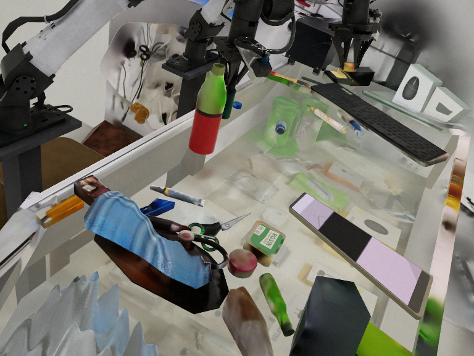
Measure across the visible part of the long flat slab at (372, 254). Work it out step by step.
Real size ~ 28.8 cm
Opposite edges: (301, 194), (427, 300)
Size in pixels = sqrt((427 - 301)**2 + (300 - 194)**2) = 165 px
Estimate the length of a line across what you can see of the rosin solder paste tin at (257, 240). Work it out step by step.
Real size ~ 5.6 cm
Opposite edges: (247, 234), (277, 252)
Size in pixels = sqrt((277 - 247)**2 + (252 - 234)**2) = 35 px
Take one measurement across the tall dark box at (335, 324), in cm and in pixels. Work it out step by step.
Real size ~ 7.9 cm
Opposite edges: (302, 311), (363, 335)
Size in pixels = sqrt((363 - 302)**2 + (335 - 311)**2) = 66 px
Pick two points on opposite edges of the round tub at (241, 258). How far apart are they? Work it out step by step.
Real size ~ 4.6 cm
Opposite edges: (239, 278), (245, 249)
Size in pixels = sqrt((245 - 239)**2 + (278 - 249)**2) = 30 px
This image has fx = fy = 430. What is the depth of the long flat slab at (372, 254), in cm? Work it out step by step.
Depth = focal length * real size / size in pixels = 430 * 28.8 / 165 = 75.1 cm
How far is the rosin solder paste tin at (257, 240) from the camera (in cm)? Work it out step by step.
Depth = focal length * real size / size in pixels = 430 * 5.6 / 35 = 68.8 cm
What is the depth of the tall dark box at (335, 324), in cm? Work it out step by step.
Depth = focal length * real size / size in pixels = 430 * 7.9 / 66 = 51.5 cm
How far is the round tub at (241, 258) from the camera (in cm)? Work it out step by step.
Depth = focal length * real size / size in pixels = 430 * 4.6 / 30 = 65.9 cm
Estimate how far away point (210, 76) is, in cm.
83.0
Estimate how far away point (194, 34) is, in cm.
120.6
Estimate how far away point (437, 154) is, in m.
1.131
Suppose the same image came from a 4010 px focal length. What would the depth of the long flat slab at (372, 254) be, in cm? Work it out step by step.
Depth = focal length * real size / size in pixels = 4010 * 28.8 / 165 = 699.9 cm
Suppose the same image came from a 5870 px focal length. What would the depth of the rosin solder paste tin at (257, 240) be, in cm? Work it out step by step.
Depth = focal length * real size / size in pixels = 5870 * 5.6 / 35 = 939.2 cm
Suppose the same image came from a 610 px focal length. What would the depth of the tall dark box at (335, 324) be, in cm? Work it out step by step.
Depth = focal length * real size / size in pixels = 610 * 7.9 / 66 = 73.0 cm
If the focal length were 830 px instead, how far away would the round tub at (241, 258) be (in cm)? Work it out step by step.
Depth = focal length * real size / size in pixels = 830 * 4.6 / 30 = 127.3 cm
